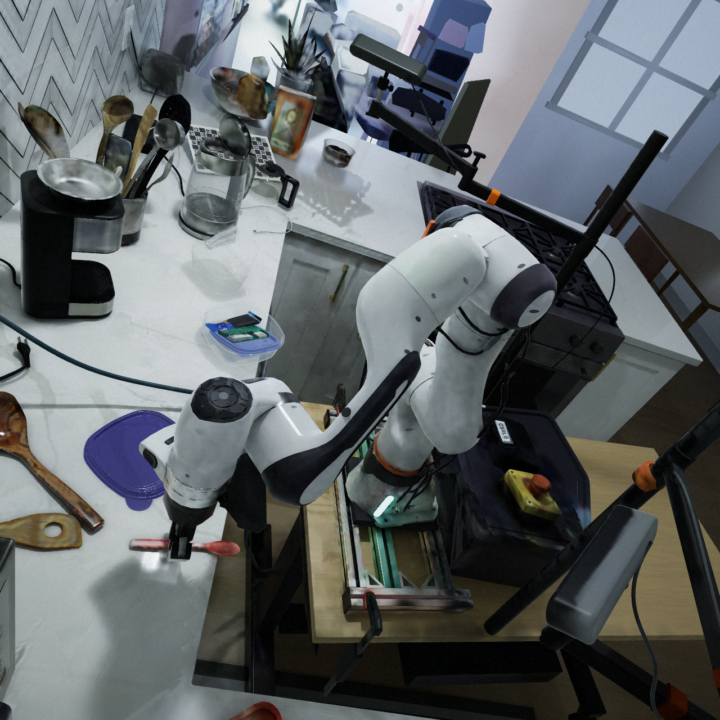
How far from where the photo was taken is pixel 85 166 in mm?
1071

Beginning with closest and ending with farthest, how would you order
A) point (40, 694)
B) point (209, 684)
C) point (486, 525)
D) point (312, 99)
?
point (40, 694), point (486, 525), point (209, 684), point (312, 99)

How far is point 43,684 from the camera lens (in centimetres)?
70.9

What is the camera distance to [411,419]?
1.143 metres

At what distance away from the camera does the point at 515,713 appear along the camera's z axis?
1.863 m

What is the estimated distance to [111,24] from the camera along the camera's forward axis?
5.387ft

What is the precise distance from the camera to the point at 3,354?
1036mm

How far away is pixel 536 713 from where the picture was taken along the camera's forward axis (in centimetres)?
189.6

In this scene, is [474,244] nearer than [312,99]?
Yes

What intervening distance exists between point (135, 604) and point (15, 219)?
961mm

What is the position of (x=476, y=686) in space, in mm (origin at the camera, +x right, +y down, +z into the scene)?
(387, 1083, 1887)

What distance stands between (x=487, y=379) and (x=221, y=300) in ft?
2.350

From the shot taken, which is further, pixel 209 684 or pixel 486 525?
pixel 209 684

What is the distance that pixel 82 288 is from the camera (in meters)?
1.163

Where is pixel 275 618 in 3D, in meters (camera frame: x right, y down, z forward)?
(-0.234, 0.716, 1.576)

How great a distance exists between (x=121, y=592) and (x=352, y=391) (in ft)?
5.020

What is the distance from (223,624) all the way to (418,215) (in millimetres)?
1567
